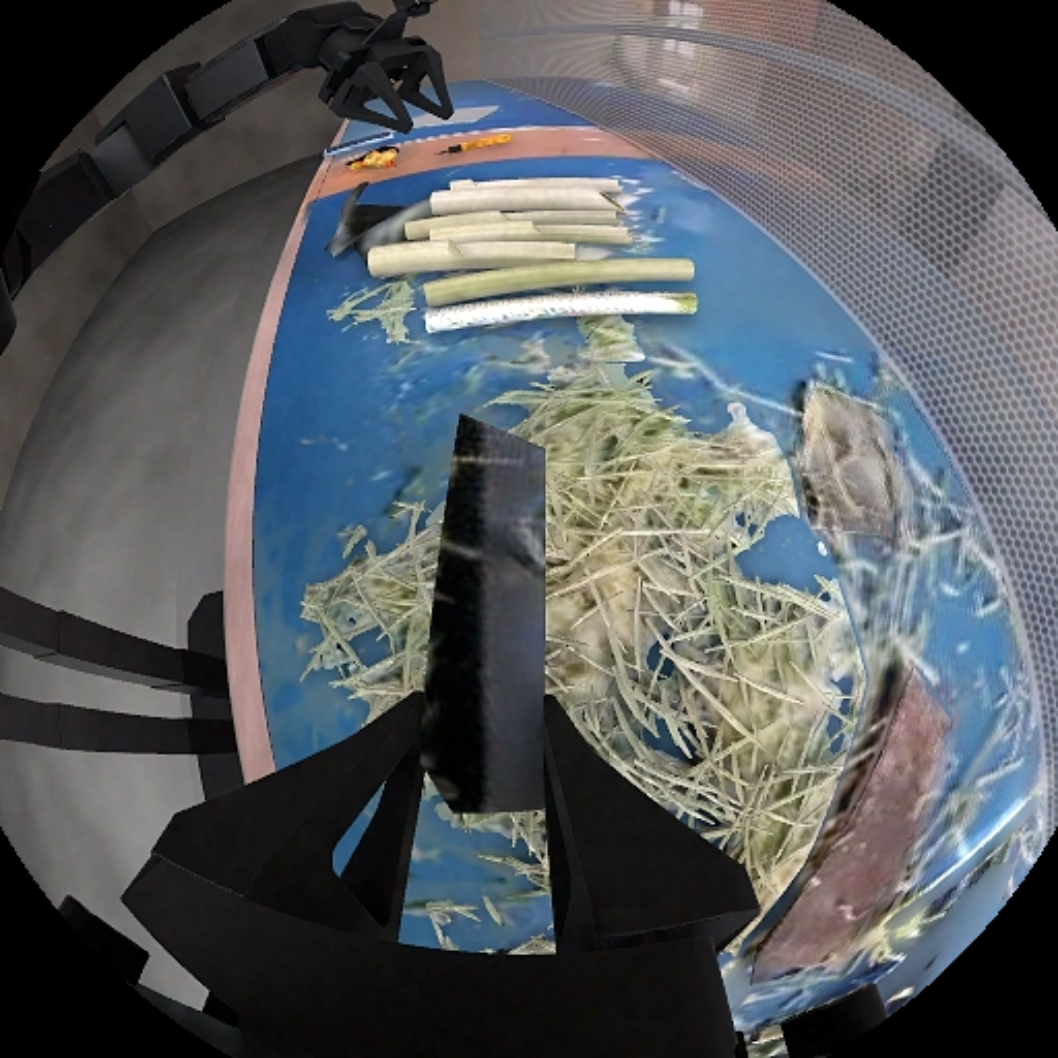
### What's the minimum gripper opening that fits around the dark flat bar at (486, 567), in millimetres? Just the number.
31

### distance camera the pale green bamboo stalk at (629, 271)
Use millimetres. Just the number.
299

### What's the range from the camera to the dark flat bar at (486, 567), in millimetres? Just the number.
115

